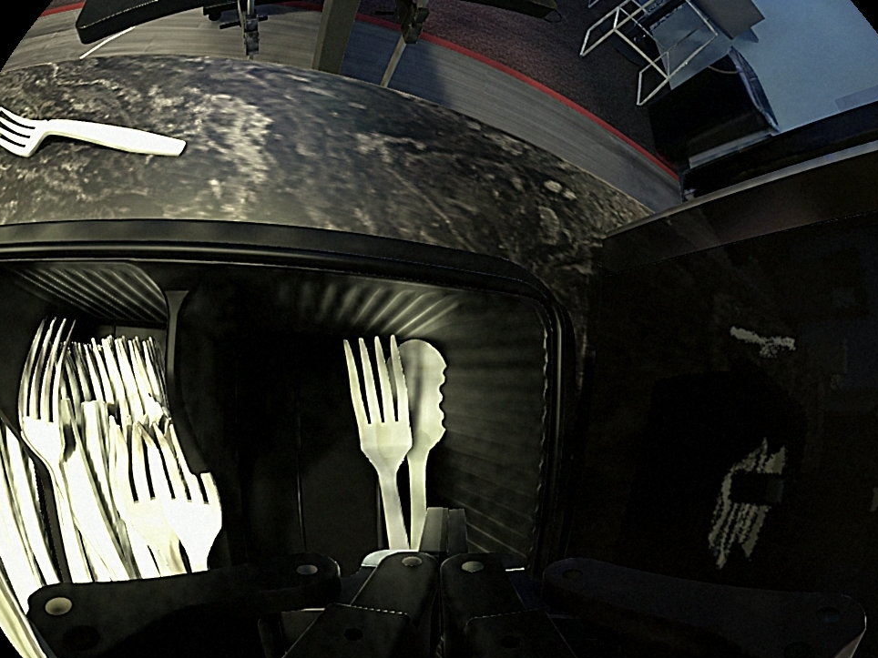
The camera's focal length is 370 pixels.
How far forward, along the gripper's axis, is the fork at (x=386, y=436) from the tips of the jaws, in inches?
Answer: Roughly 2.1in
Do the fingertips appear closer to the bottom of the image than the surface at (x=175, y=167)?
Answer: Yes
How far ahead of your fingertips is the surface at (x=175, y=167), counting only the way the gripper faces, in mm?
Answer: Roughly 10mm
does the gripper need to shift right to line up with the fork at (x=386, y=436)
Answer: No
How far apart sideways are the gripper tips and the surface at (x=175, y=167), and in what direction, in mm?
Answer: 137mm to the left
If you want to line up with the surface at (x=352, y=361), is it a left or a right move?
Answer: Left
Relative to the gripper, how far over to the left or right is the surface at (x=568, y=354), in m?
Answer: 0.042m to the right
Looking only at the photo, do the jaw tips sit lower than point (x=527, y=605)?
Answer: No
